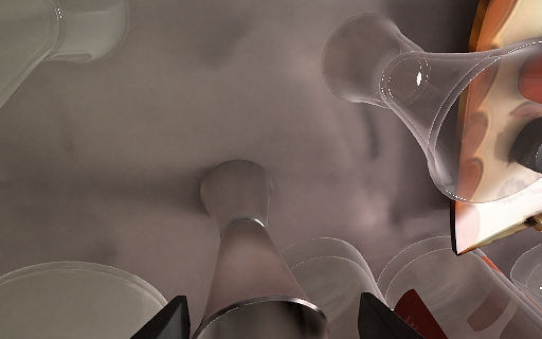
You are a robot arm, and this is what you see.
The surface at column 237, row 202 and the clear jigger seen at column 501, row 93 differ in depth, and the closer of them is the clear jigger seen at column 501, row 93.
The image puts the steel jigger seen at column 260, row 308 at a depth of 5.0 inches.
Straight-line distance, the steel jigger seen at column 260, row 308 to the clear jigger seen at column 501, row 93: 4.3 inches.
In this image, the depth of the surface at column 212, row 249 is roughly 7.6 inches.
